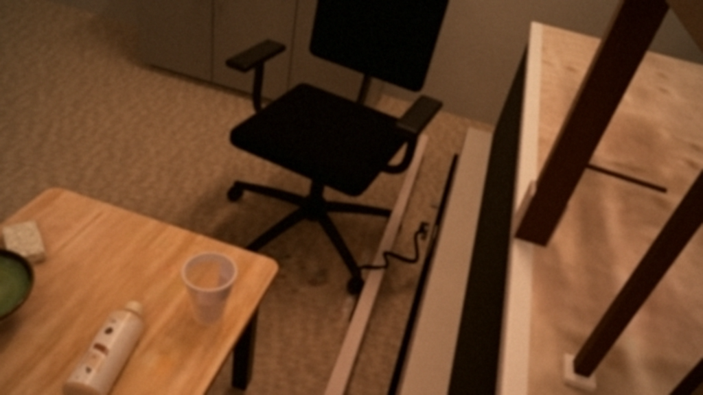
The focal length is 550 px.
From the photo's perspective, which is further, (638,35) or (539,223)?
(539,223)

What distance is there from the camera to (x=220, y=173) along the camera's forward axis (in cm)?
225.1

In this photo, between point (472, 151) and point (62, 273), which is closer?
point (62, 273)

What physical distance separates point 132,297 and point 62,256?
0.199 m

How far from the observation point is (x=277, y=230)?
1870 mm

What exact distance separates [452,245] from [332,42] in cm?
80.4

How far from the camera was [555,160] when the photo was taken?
3.043 ft

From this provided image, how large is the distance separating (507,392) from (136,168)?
5.990 feet

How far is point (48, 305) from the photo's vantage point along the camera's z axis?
1082 mm

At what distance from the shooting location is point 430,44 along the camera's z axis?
1759 mm

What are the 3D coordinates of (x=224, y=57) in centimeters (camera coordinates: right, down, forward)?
(-61.7, -68.1, 266.1)

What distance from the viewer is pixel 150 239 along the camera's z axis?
126.9 centimetres

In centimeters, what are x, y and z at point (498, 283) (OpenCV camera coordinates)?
(30.2, 17.8, 113.1)

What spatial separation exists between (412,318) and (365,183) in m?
0.465

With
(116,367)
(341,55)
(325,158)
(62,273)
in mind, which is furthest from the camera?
(341,55)

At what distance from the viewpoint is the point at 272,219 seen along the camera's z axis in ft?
6.837

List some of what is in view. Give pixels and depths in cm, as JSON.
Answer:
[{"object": "translucent plastic cup", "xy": [209, 275], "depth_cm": 111.6}, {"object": "office chair", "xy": [366, 136], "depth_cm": 176.8}, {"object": "white bottle", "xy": [120, 336], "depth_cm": 98.2}]

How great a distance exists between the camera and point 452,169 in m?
2.446
